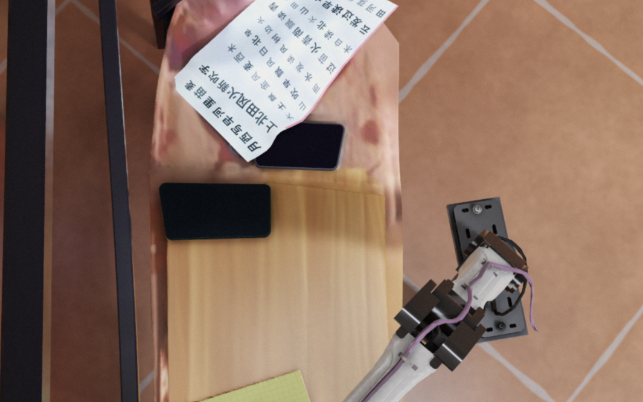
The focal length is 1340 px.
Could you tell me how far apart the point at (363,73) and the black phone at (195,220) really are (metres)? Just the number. 0.35
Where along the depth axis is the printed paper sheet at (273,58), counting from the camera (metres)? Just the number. 2.05
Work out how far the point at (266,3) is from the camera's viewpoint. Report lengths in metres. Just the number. 2.07
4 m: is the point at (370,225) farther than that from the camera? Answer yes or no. No
